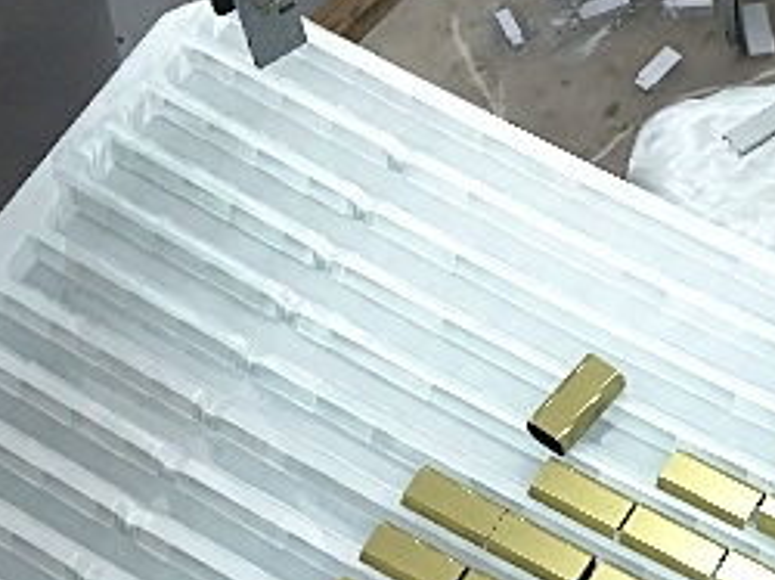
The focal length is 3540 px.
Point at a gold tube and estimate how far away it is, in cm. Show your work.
Location: (553, 432)
Endpoints: (541, 443), (610, 366)
Apparent size = √((610 - 541)² + (443 - 366)²) = 103 px
Physical size ≈ 4.1 cm
Distance from the camera = focal length × physical size / apparent size = 3540 × 4.1 / 103 = 140.9 cm
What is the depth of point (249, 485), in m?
1.406
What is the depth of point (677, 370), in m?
1.426
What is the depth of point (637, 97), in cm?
180.3
